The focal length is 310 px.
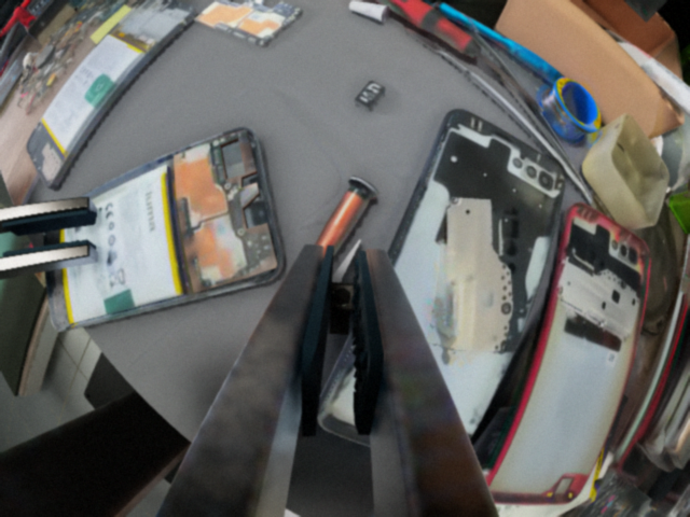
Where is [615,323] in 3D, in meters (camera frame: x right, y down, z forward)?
(0.143, 0.034, 0.115)

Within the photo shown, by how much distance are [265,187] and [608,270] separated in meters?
0.18

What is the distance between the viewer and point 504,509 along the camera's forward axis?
11.0 cm

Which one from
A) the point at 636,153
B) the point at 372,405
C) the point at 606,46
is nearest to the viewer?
the point at 372,405

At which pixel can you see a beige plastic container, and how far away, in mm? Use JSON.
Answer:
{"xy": [618, 164], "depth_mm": 128}

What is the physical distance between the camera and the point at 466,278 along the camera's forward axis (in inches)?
4.74

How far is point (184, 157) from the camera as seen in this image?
0.414 ft

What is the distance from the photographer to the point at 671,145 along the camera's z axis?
0.328ft

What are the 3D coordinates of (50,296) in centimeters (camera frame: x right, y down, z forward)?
(-17.7, 2.3, 12.2)

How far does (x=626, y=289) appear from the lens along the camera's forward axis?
117mm

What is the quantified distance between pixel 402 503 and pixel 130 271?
14.7cm

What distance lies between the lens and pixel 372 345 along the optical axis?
4.4 cm

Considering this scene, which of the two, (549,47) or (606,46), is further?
(549,47)

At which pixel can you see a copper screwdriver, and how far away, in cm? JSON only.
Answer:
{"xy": [334, 229], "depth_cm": 11.9}

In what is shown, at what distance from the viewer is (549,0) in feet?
0.31

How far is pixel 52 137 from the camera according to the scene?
129 mm

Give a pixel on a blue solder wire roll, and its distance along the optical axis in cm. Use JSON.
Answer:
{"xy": [565, 127], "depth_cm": 12.6}

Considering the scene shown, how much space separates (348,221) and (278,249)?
0.100 feet

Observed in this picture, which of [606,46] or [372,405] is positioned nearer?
[372,405]

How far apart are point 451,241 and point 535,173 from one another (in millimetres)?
63

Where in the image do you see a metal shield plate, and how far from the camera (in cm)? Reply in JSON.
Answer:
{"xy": [485, 319], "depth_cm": 11.8}
